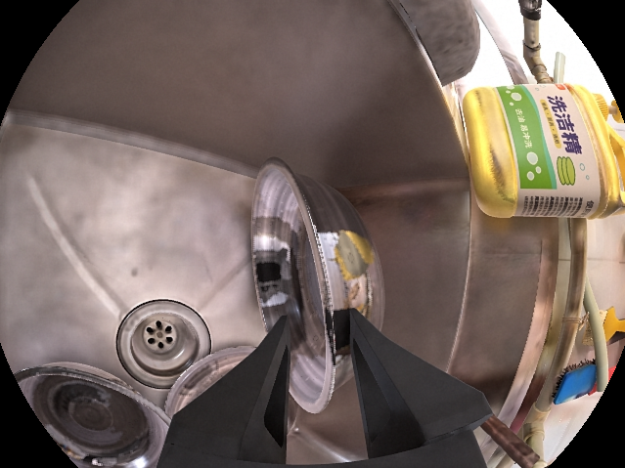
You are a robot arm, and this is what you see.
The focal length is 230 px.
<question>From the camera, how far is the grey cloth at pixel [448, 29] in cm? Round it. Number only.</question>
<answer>4</answer>
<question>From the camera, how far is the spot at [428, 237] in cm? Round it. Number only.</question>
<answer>23</answer>
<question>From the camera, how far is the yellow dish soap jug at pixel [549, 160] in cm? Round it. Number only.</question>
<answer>12</answer>
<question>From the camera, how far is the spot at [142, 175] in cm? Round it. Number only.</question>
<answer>17</answer>
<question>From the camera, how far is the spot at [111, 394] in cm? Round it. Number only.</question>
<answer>13</answer>
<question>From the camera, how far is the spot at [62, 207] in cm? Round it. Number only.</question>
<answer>11</answer>
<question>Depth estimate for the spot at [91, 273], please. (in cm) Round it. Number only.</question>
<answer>14</answer>
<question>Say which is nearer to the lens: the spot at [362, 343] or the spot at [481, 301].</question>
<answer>spot at [362, 343]</answer>
